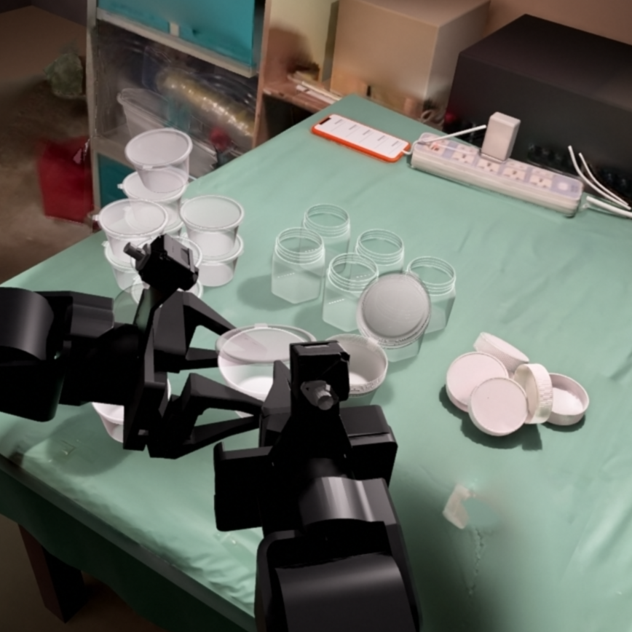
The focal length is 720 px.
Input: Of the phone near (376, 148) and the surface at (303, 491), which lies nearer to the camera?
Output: the surface at (303, 491)
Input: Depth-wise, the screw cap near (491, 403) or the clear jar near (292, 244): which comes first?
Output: the screw cap
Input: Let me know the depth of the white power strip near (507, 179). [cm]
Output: 102.8 cm
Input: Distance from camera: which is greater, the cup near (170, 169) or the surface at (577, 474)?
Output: the cup near (170, 169)
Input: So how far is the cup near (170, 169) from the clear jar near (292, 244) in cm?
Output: 15.9 cm
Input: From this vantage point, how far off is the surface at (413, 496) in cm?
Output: 63.3 cm
